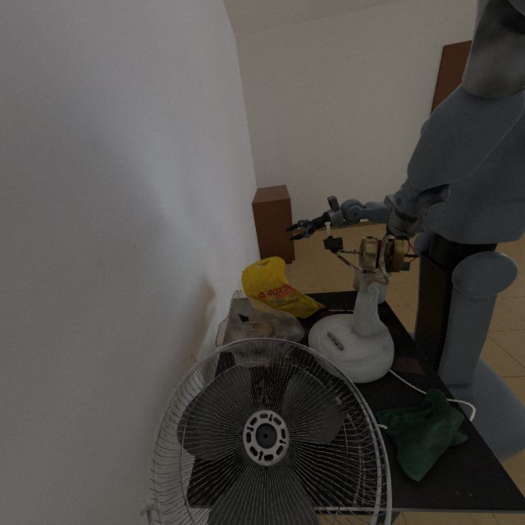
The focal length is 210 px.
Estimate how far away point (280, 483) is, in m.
0.368
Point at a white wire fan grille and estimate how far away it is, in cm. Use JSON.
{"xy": [271, 452], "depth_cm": 40.7}
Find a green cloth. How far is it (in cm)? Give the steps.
Location: (420, 431)
Edge pixels: (397, 446), (463, 415)
Size in pixels = √((463 - 397)² + (446 - 415)²) = 73 px
Real size ≈ 13.8 cm
Distance from the camera = focal length × real size / size in pixels = 210 × 13.8 / 73 = 39.7 cm
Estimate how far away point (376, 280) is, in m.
0.499
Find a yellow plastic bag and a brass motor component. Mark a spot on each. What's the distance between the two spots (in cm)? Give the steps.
Yellow plastic bag: pixel (267, 286), depth ≈ 77.7 cm
Brass motor component: pixel (396, 248), depth ≈ 46.1 cm
Offset in the image plane ≈ 29.6 cm
Depth offset = 77.7 - 46.1 = 31.6 cm
Distance = √(offset in the image plane² + depth offset²) = √(29.6² + 31.6²) = 43.3 cm
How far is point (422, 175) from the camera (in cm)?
40.5
